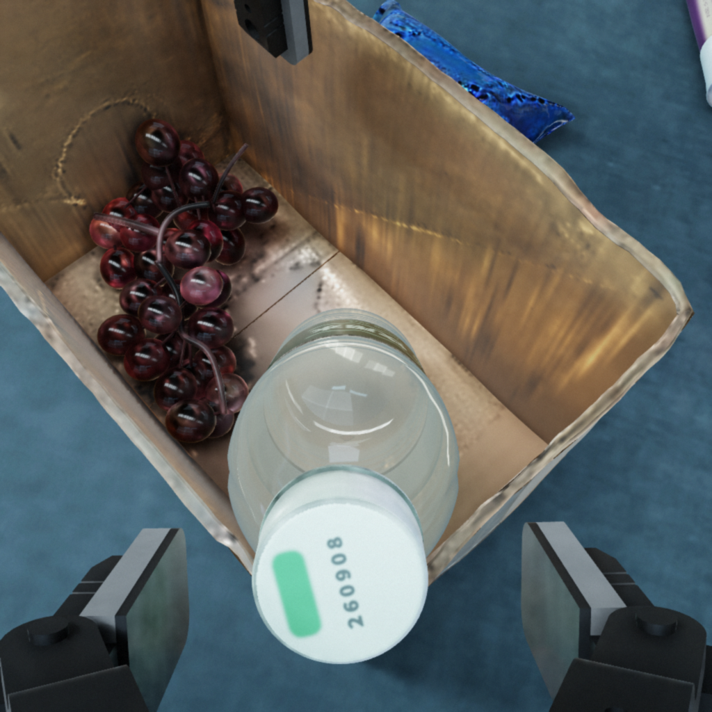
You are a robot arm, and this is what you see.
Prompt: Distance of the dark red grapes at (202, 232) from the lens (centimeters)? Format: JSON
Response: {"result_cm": 36.3}

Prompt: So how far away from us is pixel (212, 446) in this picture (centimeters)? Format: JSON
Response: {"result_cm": 36.6}

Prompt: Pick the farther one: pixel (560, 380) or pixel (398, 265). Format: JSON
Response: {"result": "pixel (398, 265)"}

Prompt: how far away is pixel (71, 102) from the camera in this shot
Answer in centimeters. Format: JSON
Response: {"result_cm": 32.6}

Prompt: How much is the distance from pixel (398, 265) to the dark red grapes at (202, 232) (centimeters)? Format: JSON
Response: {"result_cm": 8.8}

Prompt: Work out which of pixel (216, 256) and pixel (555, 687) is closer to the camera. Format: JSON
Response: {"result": "pixel (555, 687)"}

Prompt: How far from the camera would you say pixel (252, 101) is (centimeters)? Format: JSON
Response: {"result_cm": 36.0}

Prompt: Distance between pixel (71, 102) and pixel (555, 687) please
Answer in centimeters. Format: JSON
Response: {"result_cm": 28.9}

